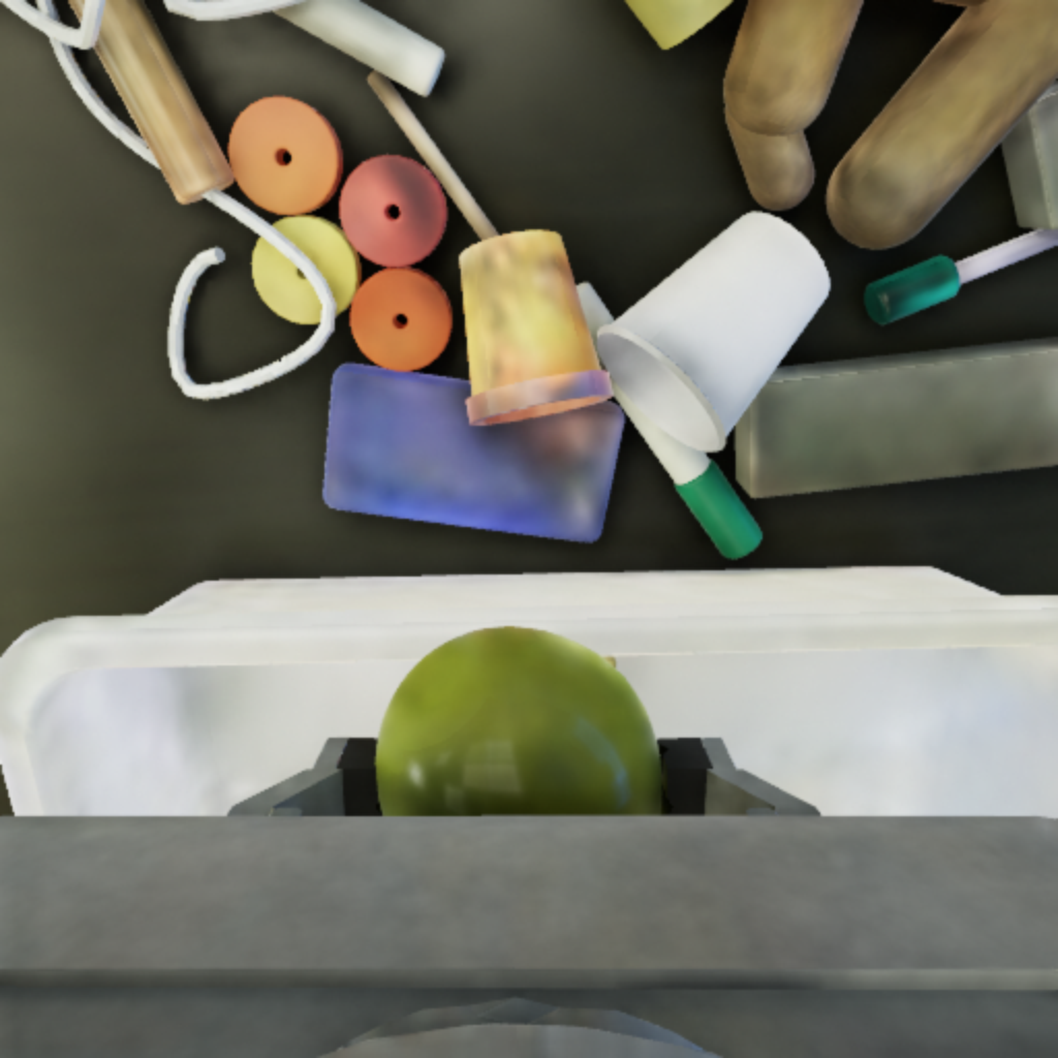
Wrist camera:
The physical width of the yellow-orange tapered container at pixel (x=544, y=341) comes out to 0.039m.
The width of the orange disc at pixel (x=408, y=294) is 0.036m.
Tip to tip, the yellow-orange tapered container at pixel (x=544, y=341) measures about 0.066m.
